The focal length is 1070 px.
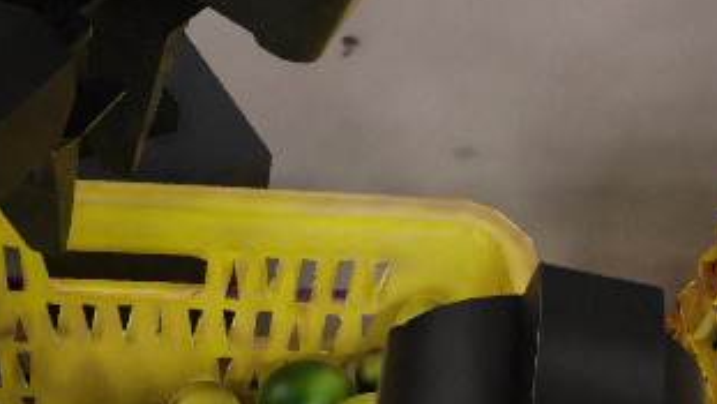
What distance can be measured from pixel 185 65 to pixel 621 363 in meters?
0.506

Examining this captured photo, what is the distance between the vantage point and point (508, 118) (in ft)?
3.056

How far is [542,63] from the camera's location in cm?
99.0

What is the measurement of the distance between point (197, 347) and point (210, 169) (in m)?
0.105

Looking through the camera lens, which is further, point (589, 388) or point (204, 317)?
point (204, 317)

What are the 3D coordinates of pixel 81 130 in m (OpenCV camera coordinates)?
(-0.064, -0.017, 0.245)

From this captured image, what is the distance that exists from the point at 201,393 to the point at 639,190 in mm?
488

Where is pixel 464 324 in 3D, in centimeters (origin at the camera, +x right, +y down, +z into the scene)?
(1.7, 2.0, 18.0)

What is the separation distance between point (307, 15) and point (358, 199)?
235mm

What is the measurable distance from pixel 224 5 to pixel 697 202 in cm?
71.8

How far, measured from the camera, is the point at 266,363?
0.539 m

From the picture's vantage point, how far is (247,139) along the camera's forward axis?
60.1cm

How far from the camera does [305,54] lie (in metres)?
0.250

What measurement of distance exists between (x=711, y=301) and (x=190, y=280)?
32.9 centimetres

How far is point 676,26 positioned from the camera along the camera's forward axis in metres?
1.058

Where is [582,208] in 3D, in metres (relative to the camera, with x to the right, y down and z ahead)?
(0.176, 0.005, 0.870)

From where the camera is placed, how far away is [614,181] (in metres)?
0.897

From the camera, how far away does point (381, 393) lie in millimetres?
190

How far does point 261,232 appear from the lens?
467 mm
